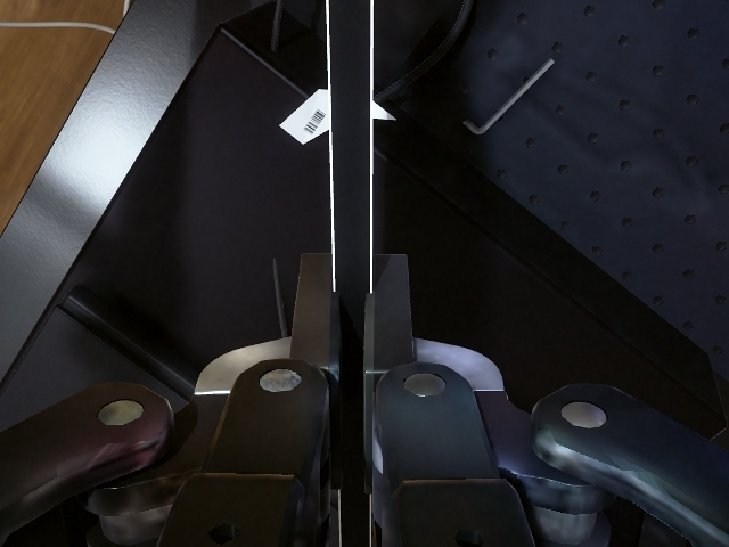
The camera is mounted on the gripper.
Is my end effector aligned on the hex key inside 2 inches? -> Nope.
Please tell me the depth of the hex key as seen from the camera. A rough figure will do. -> 19 inches.
